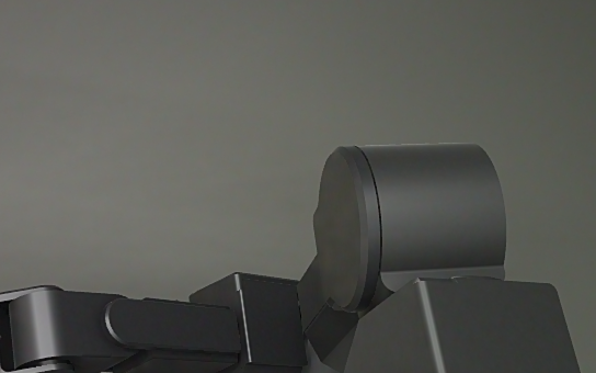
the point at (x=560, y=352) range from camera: 66.2 centimeters.
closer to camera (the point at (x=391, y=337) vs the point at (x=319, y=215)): The point at (x=391, y=337).
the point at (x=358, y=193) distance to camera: 67.8 centimeters.
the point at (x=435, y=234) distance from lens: 68.2 centimeters.
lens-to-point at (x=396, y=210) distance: 67.7 centimeters.
